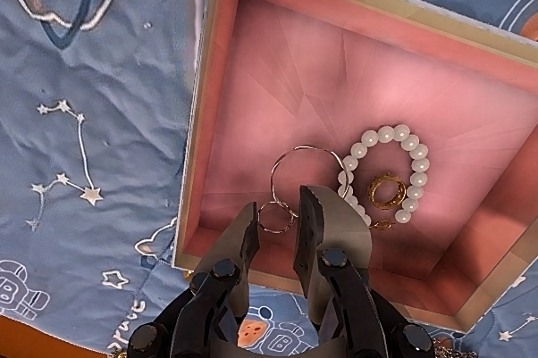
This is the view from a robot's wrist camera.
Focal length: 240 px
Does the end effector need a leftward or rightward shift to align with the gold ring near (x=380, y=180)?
right
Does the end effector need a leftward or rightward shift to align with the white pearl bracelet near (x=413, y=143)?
right
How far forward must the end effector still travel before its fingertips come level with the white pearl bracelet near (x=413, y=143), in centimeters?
approximately 3.8 centimeters
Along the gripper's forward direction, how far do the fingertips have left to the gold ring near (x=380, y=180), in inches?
approximately 1.2 inches
